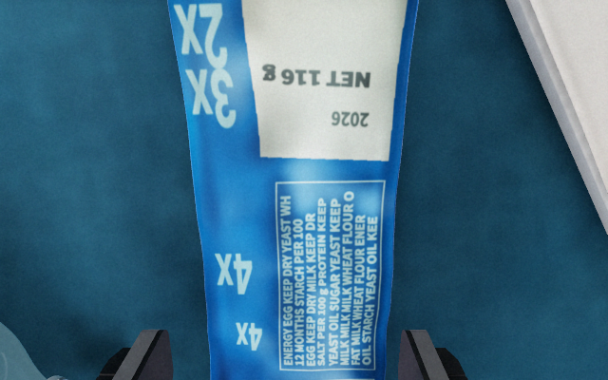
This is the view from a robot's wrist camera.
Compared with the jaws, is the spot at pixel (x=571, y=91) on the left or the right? I'm going with right.
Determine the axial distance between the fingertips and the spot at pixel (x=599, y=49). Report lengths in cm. 1.6 cm or so.
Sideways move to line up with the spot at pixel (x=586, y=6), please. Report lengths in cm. About 8.5 cm right, I think.
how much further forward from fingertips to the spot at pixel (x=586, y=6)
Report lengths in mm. Around 16 mm forward.
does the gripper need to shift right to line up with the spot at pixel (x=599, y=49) Yes
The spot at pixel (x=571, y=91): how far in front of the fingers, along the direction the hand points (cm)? 1.7 cm more.
